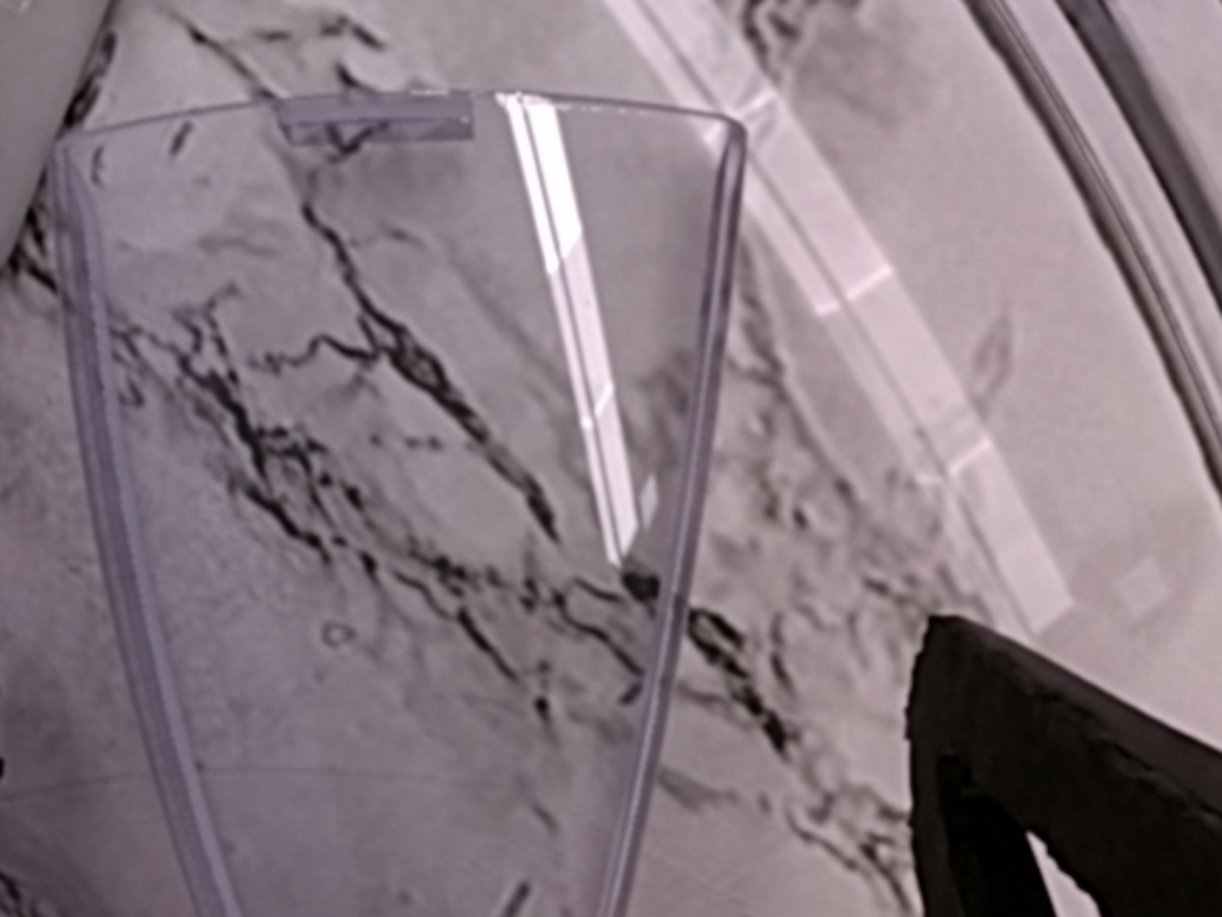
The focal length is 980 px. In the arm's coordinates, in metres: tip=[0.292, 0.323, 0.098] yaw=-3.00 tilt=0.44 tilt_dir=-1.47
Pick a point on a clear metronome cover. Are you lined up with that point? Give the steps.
Clear metronome cover: pixel (411, 291)
Where the gripper would land: (434, 654)
Gap right in the picture ≈ -0.002 m
Gap up in the picture ≈ 0.036 m
Picture right, in the arm's axes = (cos(yaw), sin(yaw)) = (cos(-3.00), sin(-3.00)) = (-0.990, -0.141)
Picture up, in the arm's axes = (-sin(yaw), cos(yaw)) = (0.141, -0.990)
Move = gap right · picture right + gap up · picture up = -0.002 · (-0.990, -0.141) + 0.036 · (0.141, -0.990) = (0.007, -0.035) m
Goal = tip + move = (0.292, 0.323) + (0.007, -0.035) = (0.299, 0.288) m
Length of the move = √(0.007² + (-0.035)²) = 0.036 m
Lined up (within 0.02 m)? 0.036 ≥ 0.02, so no
